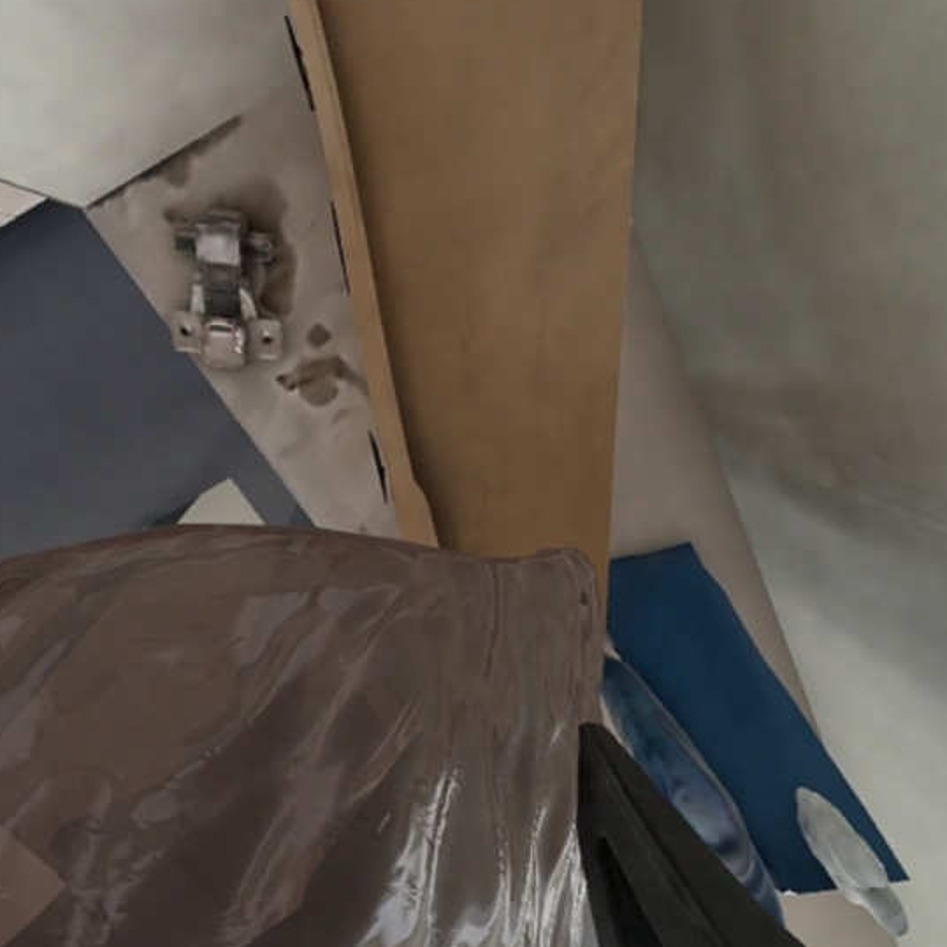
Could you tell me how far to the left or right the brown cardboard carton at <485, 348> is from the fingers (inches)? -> 1.0 to the right
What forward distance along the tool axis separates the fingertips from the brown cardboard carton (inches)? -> 3.8
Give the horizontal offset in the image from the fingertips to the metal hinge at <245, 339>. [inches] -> 3.7 to the left
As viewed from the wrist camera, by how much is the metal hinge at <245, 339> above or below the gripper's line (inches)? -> 1.5 up
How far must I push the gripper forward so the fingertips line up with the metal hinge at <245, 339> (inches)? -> 8.1
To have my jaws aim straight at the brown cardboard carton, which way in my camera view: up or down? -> up
